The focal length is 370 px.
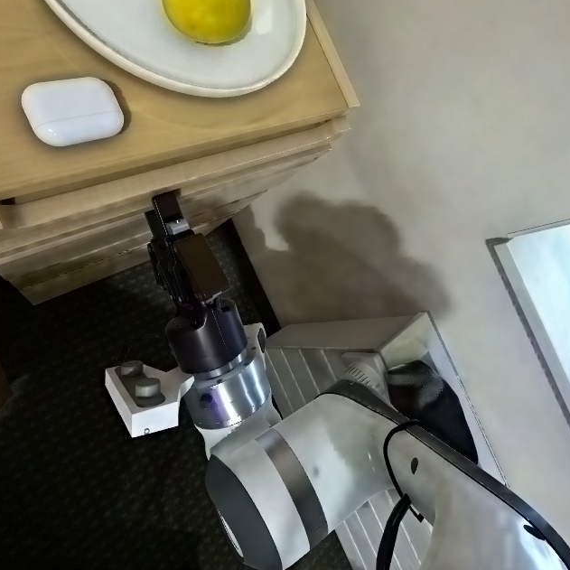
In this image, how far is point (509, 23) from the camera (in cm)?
35.2

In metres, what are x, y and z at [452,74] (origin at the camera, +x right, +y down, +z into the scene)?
(0.203, -0.259, 0.417)

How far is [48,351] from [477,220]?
907mm

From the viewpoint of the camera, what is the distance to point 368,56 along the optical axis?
1.597 ft

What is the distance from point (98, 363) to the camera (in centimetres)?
91.3

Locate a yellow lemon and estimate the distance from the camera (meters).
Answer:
(211, 5), 0.261 meters

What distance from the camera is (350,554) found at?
0.970 metres

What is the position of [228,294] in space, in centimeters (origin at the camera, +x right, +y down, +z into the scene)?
(-16.7, 1.2, 109.4)

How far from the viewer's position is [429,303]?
0.606 m

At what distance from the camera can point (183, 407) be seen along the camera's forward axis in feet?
3.291

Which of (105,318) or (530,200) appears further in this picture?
(105,318)

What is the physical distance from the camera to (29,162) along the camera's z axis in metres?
0.244

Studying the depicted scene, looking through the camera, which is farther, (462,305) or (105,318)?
(105,318)

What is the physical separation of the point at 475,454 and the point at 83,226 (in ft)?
1.922

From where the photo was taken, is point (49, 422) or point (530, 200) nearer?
point (530, 200)

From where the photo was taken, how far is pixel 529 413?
55.6 centimetres

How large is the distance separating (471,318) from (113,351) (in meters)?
0.795

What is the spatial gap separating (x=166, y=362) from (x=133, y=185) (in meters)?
0.754
